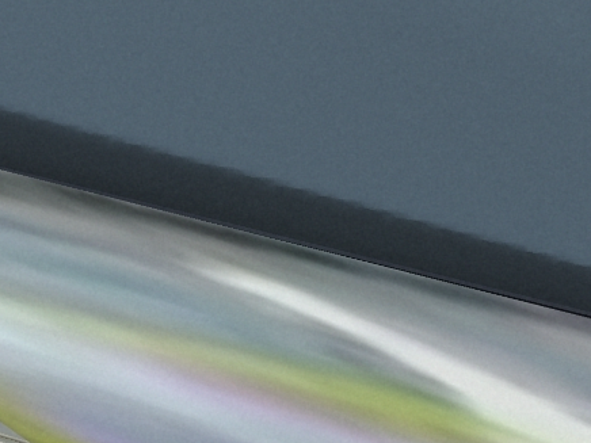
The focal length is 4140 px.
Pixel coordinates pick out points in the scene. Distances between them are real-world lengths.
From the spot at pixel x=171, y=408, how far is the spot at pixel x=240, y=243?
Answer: approx. 5.9 centimetres
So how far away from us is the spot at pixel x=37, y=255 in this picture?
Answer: approx. 42.0 centimetres
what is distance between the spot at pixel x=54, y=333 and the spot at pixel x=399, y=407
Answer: approx. 3.8 centimetres
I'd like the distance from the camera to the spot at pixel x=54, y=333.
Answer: approx. 44.3 centimetres
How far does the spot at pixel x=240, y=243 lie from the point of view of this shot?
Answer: approx. 40.2 centimetres
